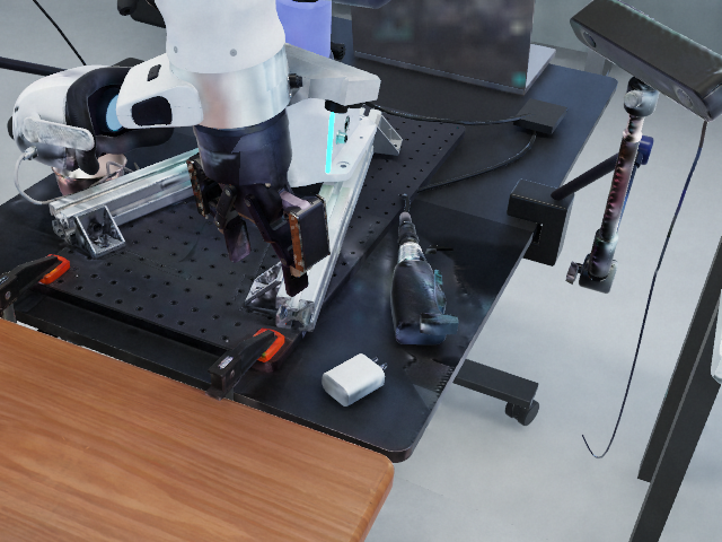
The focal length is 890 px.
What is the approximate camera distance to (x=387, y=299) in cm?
98.7

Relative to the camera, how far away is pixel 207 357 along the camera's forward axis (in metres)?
0.890

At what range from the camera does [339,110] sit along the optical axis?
720mm

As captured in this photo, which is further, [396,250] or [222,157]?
[396,250]

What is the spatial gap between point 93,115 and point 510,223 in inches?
21.02

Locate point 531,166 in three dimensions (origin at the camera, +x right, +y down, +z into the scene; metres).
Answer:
(0.243, -0.149, 1.267)

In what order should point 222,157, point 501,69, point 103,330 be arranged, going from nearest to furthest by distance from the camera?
point 222,157 → point 103,330 → point 501,69

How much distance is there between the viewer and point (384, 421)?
2.727 ft

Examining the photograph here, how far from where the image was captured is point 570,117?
1410mm

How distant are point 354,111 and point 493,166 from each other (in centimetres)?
22.7

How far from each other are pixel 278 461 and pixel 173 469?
8.8 cm

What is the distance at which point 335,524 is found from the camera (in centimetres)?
70.9

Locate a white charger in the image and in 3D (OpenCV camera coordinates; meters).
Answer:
[354,382], at (-0.006, 0.105, 0.838)

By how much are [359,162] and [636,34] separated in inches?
19.61

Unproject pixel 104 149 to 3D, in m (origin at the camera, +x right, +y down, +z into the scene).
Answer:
(-0.312, -0.147, 1.080)

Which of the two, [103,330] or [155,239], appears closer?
[103,330]

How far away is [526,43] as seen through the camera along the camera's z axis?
54.78 inches

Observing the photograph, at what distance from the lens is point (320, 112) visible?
1029mm
